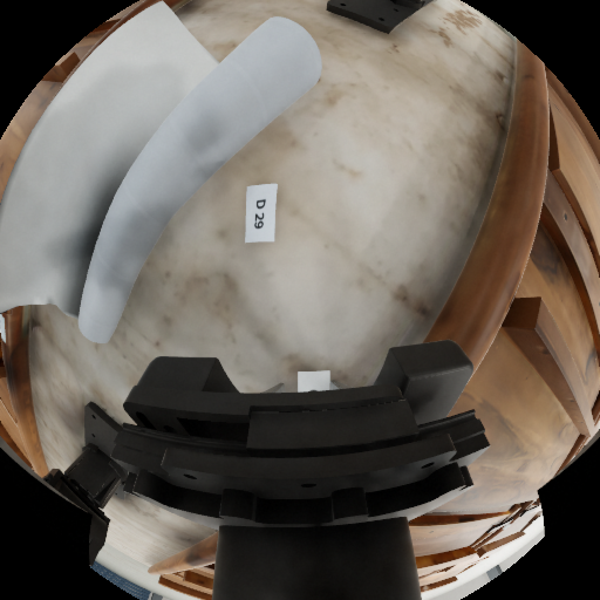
50 mm: is the white rolled sheet located at (94, 136) farther than that from the camera? Format: JSON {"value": true}
The surface at (519, 447) vs the surface at (190, 107), which is nearer the lens? Format: JSON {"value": "surface at (190, 107)"}
Give me the range from the camera to the white code label located at (263, 208). In millimeters, please. Format: JSON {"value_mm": 135}
